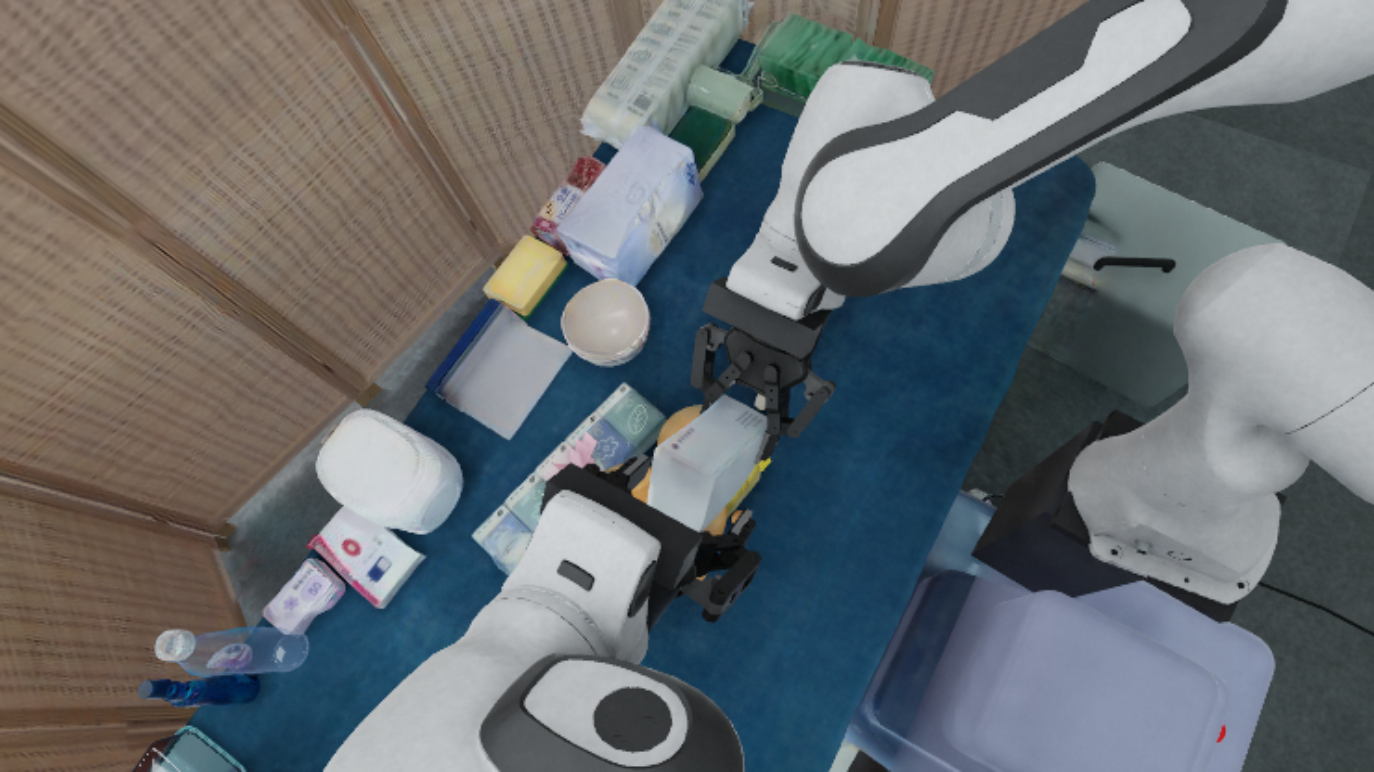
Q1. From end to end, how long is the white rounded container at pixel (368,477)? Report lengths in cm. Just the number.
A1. 17.5

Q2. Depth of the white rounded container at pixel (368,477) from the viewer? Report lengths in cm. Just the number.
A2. 82.4

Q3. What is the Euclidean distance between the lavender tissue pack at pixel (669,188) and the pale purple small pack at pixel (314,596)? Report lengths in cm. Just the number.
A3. 70.8

